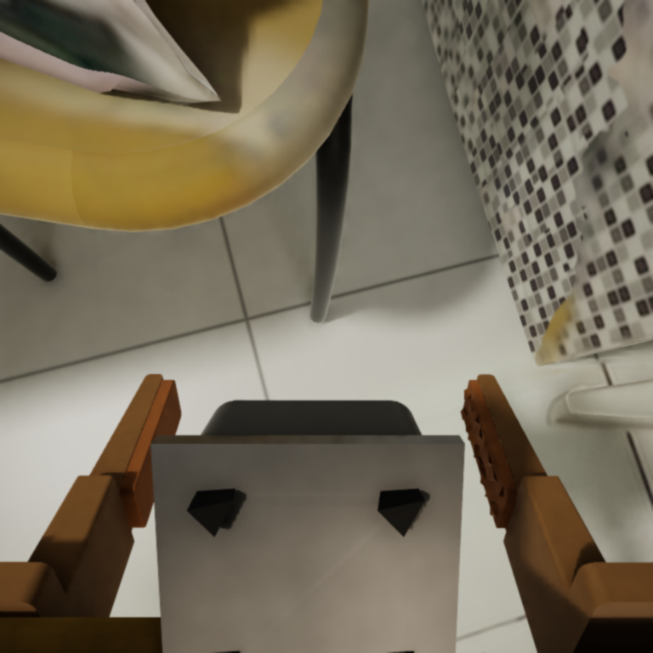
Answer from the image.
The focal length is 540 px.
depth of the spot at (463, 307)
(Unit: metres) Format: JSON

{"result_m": 0.74}

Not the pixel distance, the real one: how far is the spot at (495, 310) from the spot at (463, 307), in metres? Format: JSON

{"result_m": 0.04}

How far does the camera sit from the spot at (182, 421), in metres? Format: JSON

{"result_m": 0.69}

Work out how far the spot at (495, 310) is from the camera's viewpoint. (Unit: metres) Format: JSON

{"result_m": 0.74}

